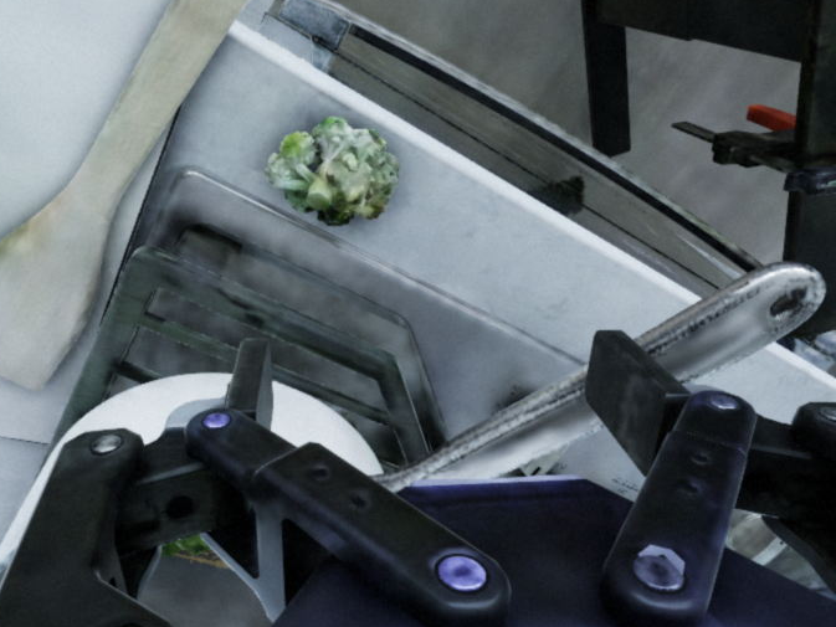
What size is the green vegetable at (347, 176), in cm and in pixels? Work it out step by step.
Real size ≈ 6.3 cm
Edge pixels: (280, 142), (389, 197)
Apparent size = √((389 - 280)² + (197 - 142)²) = 122 px
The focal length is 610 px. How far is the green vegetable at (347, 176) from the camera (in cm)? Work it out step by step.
Distance from the camera = focal length · real size / apparent size = 610 · 6.3 / 122 = 31.5 cm
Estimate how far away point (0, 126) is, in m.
0.29
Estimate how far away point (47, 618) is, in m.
0.07
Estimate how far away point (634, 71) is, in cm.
121.7
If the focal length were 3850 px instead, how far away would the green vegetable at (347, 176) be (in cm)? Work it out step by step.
Distance from the camera = focal length · real size / apparent size = 3850 · 6.3 / 122 = 198.8 cm
